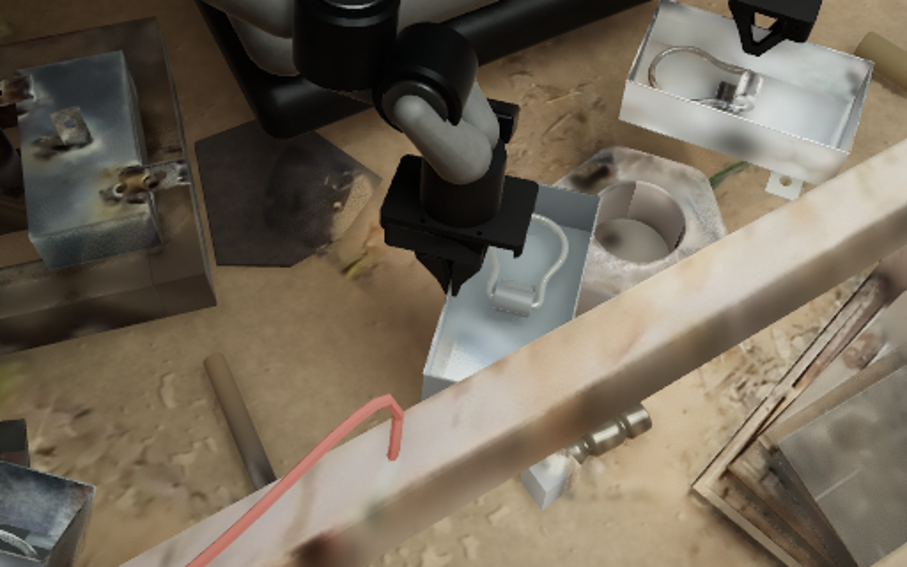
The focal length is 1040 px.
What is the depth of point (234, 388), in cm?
88.8
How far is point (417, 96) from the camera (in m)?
0.629
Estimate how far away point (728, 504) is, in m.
0.845
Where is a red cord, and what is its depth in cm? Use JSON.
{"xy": [254, 512], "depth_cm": 40.2}
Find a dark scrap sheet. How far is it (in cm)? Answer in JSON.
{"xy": [275, 202], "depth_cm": 99.8}
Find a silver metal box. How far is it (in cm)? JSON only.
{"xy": [776, 107], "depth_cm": 90.2}
